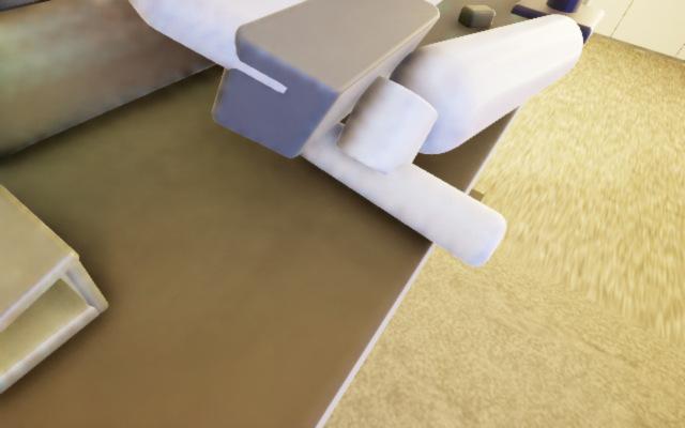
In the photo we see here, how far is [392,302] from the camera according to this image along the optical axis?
0.093 metres

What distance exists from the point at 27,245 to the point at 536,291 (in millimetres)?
1152

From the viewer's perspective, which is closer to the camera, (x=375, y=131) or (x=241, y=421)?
(x=241, y=421)

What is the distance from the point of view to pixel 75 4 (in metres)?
0.115

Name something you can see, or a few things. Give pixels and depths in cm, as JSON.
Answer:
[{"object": "white grey assembly", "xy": [322, 75], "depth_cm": 7.8}, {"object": "adapter", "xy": [483, 18], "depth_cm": 23.6}]

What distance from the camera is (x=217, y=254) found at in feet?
0.315

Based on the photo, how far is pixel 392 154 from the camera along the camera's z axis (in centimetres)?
10.2

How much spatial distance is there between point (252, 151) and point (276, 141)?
33mm

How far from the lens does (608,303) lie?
1038 mm

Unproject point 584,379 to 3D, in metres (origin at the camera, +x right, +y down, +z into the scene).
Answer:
(0.564, 0.385, 0.875)

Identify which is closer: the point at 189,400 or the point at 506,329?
the point at 189,400

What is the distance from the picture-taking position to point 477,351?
88.9cm

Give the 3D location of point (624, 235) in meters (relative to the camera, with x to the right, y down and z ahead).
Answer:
(0.930, 0.072, 1.240)

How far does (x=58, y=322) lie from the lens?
0.074 meters

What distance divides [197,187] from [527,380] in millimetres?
958

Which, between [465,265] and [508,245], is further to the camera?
[508,245]

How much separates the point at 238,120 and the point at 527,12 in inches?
10.39

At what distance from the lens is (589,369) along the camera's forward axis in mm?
893
